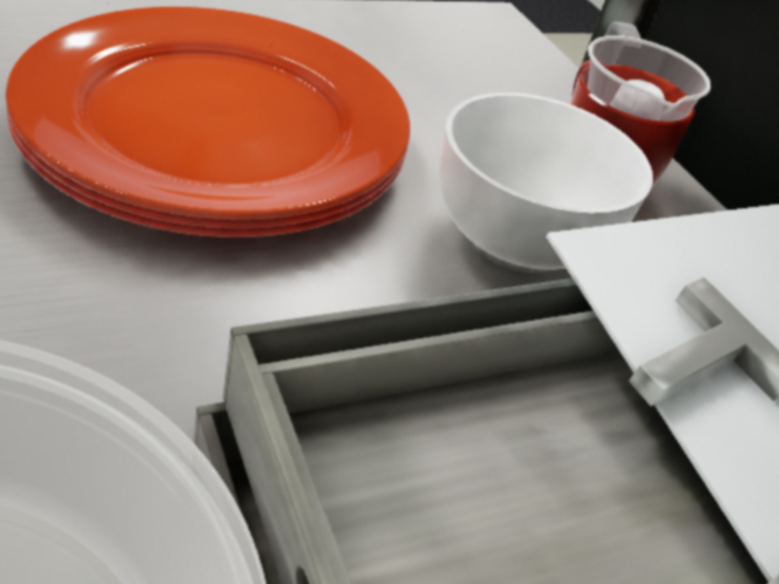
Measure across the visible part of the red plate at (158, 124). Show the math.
True span ≈ 25.3 cm
Edges: (5, 92), (410, 133)
Apparent span = √((410 - 5)² + (133 - 92)²) = 407 px
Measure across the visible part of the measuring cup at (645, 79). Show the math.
True span ≈ 8.2 cm
Edges: (588, 45), (692, 108)
Apparent span = √((692 - 588)² + (108 - 45)²) = 122 px
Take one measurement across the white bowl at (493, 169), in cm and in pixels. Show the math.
True span ≈ 11.7 cm
Edges: (441, 154), (633, 217)
Apparent span = √((633 - 441)² + (217 - 154)²) = 202 px
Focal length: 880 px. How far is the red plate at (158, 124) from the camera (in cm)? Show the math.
Distance from the camera = focal length × true span / apparent span = 880 × 25.3 / 407 = 54.7 cm
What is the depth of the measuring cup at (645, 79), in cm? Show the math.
Distance from the camera = focal length × true span / apparent span = 880 × 8.2 / 122 = 59.1 cm
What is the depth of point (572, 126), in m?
0.587
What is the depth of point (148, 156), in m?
0.539
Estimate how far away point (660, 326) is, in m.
0.404
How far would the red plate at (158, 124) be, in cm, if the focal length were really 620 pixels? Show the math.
Distance from the camera = focal length × true span / apparent span = 620 × 25.3 / 407 = 38.5 cm
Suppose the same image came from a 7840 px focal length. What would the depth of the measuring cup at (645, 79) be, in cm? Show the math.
Distance from the camera = focal length × true span / apparent span = 7840 × 8.2 / 122 = 527.0 cm
